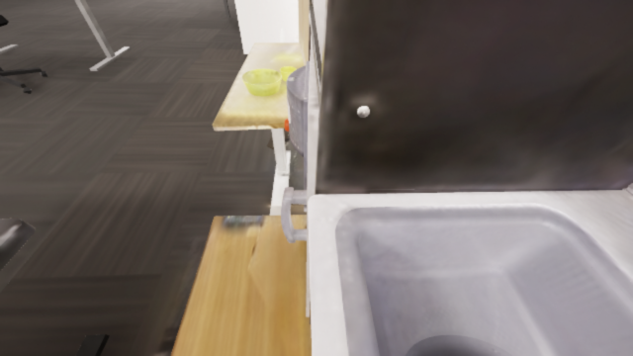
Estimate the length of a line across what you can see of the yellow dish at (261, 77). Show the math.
Physical span ≈ 10.2 cm
Opposite edges: (243, 82), (280, 82)
Span in pixels = 280 − 243 = 37 px
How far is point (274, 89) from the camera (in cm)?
66.8
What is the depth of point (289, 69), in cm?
75.9
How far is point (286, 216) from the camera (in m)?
0.27
